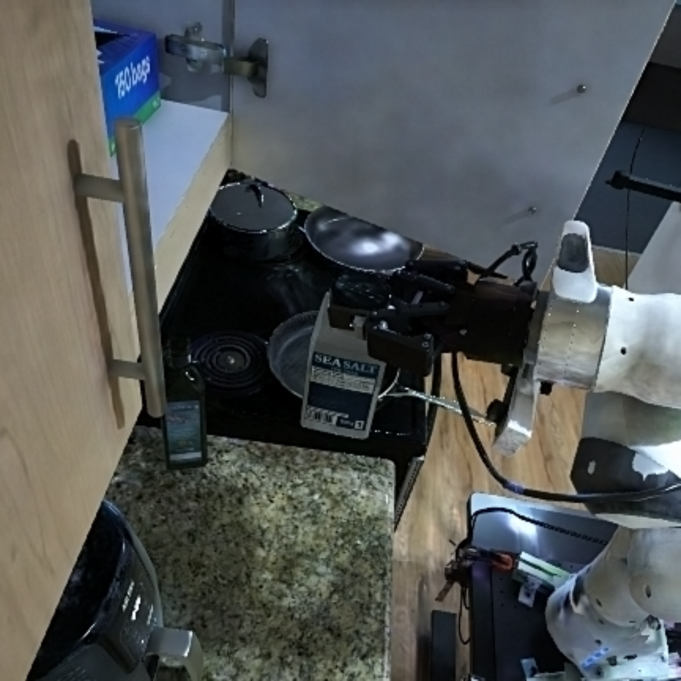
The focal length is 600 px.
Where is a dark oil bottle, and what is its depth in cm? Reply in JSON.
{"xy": [188, 432], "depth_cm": 101.2}
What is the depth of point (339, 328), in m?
0.527
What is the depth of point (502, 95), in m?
0.571
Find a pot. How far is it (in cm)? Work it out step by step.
Position in the image: (254, 241)
Edge pixels: (208, 235), (291, 239)
Apparent size = √((291 - 208)² + (239 - 235)²) = 83 px
True size ≈ 19.8 cm
Depth = focal length · true size / apparent size = 600 · 19.8 / 83 = 143.1 cm
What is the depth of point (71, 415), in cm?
32.5
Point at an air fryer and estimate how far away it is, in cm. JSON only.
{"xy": [169, 642], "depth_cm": 72.8}
